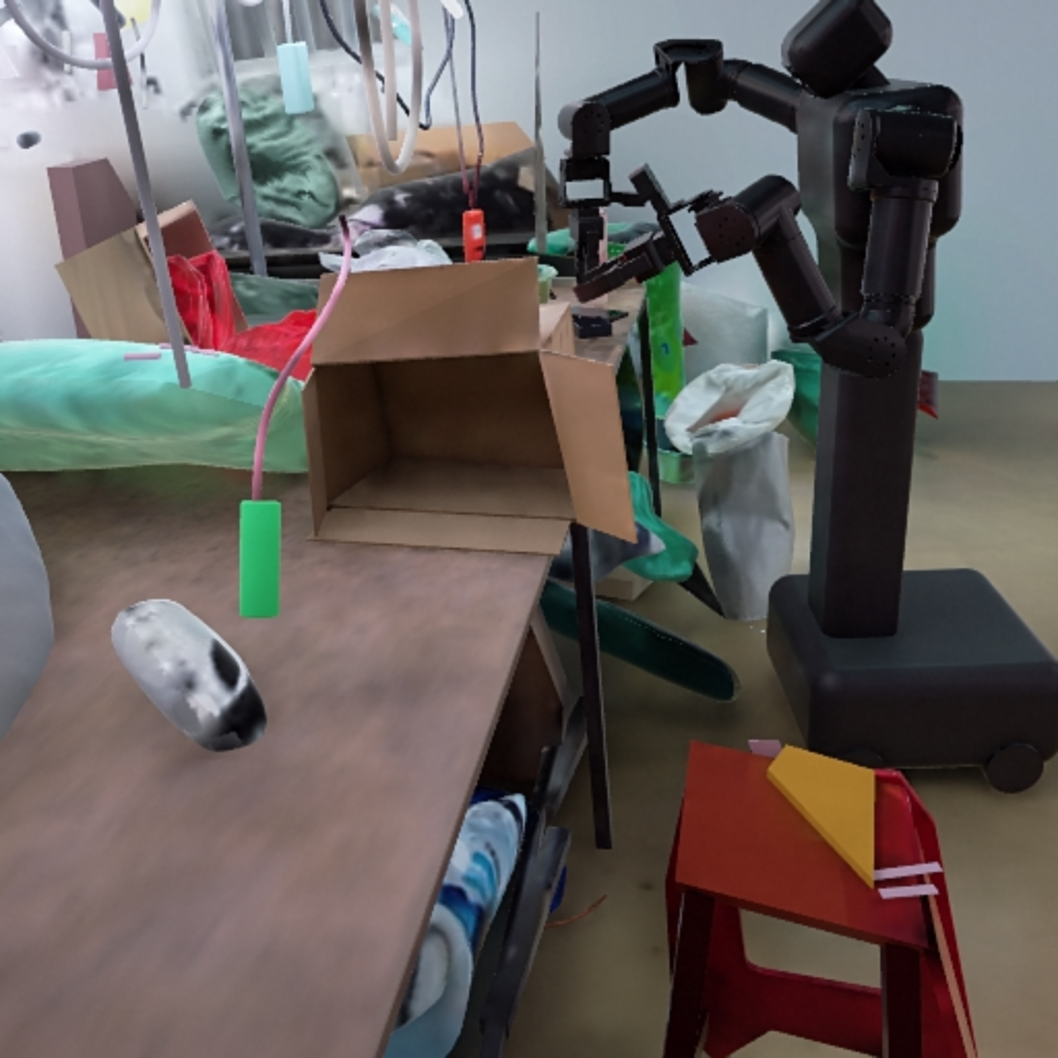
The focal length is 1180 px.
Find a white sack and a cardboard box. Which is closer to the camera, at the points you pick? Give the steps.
White sack: at (728, 439), depth ≈ 263.6 cm
Cardboard box: at (486, 459), depth ≈ 169.3 cm
Compare the depths: 169.3 < 263.6
Closer: cardboard box
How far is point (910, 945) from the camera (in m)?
1.05
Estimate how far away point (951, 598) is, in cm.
232.4
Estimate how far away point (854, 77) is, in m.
1.85
